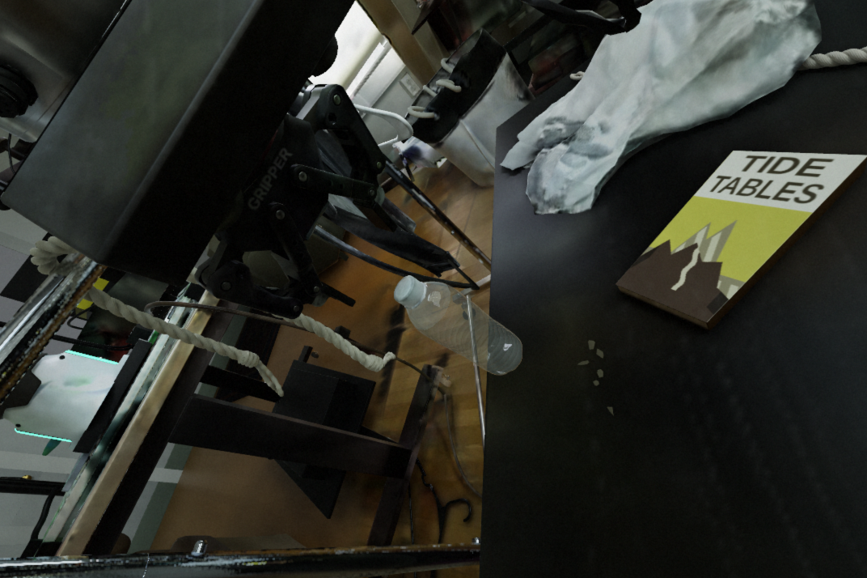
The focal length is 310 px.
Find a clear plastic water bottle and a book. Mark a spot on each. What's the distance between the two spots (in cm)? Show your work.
Clear plastic water bottle: pixel (455, 319), depth ≈ 32.2 cm
Book: pixel (746, 218), depth ≈ 28.8 cm
Difference in the image plane ≈ 28.0 cm
Depth difference = 32.2 − 28.8 = 3.4 cm
Straight-line distance = √(difference in the image plane² + depth difference²) = √(28.0² + 3.4²) = 28.2 cm
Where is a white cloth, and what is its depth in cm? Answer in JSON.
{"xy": [663, 69], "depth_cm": 37.6}
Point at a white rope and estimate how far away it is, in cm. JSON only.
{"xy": [130, 315], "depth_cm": 28.1}
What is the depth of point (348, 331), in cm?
112.3
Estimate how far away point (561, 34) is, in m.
1.19
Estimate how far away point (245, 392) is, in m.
1.65
